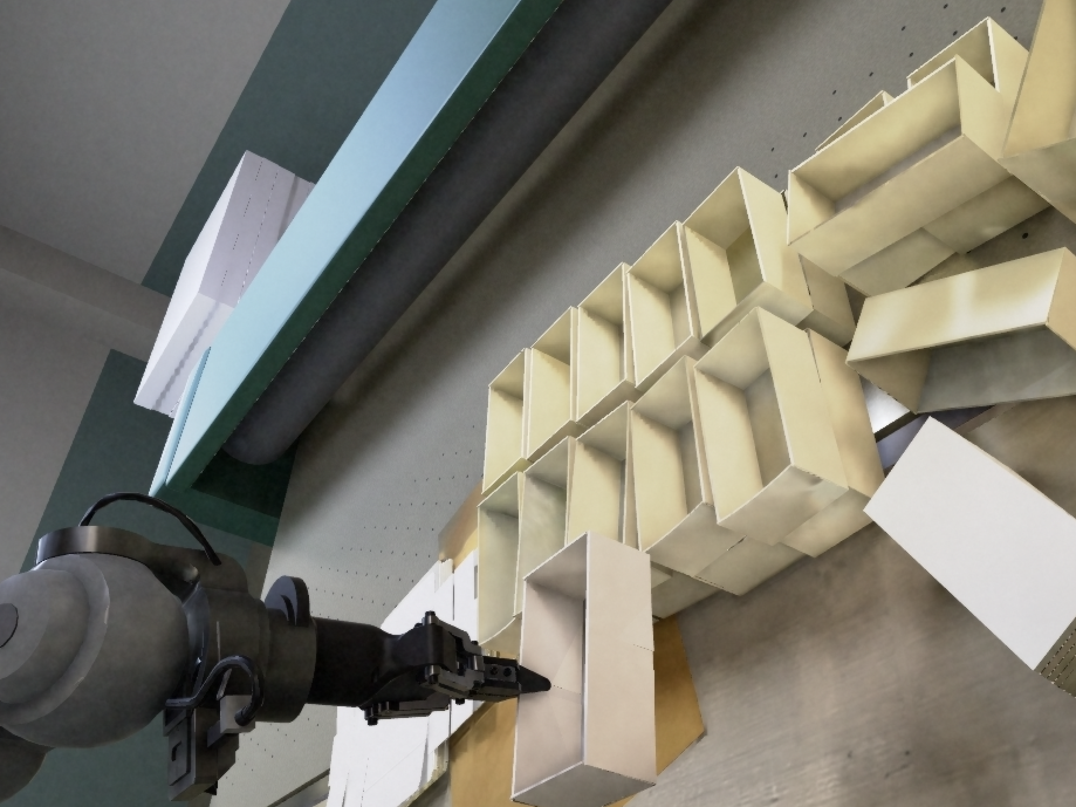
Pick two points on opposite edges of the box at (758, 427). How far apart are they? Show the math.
True size ~ 9.4 cm
Endpoints: (703, 442), (827, 409)
Size in pixels = sqrt((827 - 703)**2 + (442 - 409)**2) = 128 px
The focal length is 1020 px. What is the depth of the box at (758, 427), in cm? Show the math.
Depth = focal length * true size / size in pixels = 1020 * 9.4 / 128 = 74.9 cm
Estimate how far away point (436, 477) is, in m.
1.487
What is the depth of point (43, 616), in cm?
47.1
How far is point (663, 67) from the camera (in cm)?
137.4
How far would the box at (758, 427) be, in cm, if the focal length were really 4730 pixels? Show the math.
Depth = focal length * true size / size in pixels = 4730 * 9.4 / 128 = 347.4 cm
